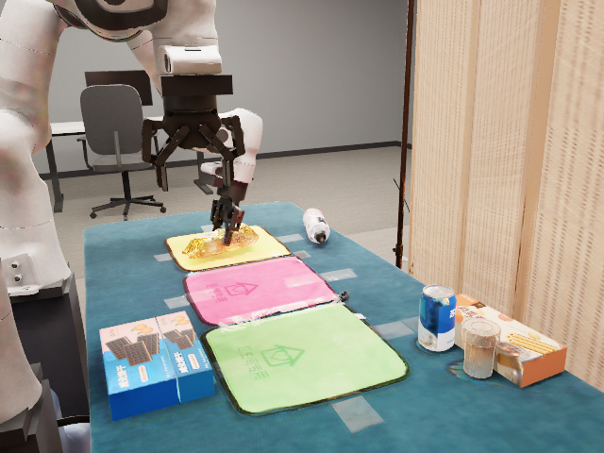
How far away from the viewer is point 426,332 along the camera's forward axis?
2.872 feet

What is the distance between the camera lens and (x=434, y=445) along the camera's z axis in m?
0.67

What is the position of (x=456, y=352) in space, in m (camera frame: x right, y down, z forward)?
(0.264, 0.215, 0.878)

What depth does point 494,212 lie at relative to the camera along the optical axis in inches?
60.72

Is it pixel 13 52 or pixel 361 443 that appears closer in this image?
pixel 361 443

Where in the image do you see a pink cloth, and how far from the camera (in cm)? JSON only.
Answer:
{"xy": [242, 299], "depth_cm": 109.4}

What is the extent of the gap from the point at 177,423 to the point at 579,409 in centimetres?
56.9

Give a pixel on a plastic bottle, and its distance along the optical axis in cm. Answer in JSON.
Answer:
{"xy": [312, 216], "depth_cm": 147.8}

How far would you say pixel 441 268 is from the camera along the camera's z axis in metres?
2.08

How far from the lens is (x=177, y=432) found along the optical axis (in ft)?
2.31

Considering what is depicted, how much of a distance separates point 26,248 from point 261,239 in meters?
0.60

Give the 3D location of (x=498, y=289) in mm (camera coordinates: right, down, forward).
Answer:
(581, 185, 1514)

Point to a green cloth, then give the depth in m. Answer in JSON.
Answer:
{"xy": [324, 347], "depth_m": 0.898}

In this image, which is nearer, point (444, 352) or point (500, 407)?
point (500, 407)

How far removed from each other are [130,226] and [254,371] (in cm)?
96.7

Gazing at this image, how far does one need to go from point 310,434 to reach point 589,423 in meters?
0.38

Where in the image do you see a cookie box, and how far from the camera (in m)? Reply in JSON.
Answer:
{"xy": [188, 355], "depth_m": 0.810}

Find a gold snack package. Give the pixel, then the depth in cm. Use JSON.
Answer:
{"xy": [196, 249], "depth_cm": 129.6}

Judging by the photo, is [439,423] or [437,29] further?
[437,29]

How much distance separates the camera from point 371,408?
0.74 m

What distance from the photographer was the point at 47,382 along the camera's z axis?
831 mm

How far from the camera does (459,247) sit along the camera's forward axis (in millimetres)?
1917
